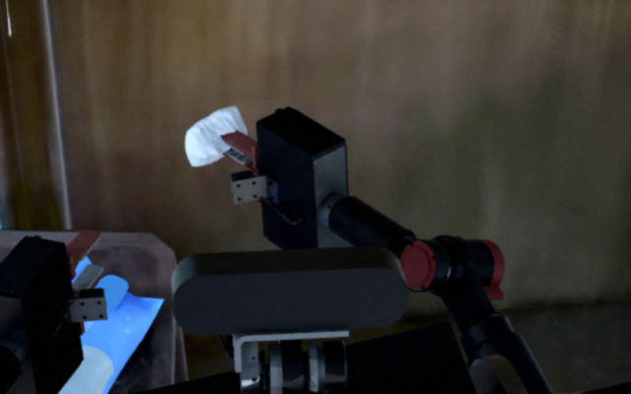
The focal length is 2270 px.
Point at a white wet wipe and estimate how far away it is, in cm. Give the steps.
Location: (206, 133)
Opposite edges: (186, 152), (242, 120)
Size in the image = √((242 − 186)² + (152 − 120)²) = 64 px
Real size ≈ 7.0 cm
Distance = focal length × real size / size in the image = 2270 × 7.0 / 64 = 248.3 cm
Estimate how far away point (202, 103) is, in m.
2.668
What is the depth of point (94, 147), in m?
2.710
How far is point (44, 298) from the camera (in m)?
2.112
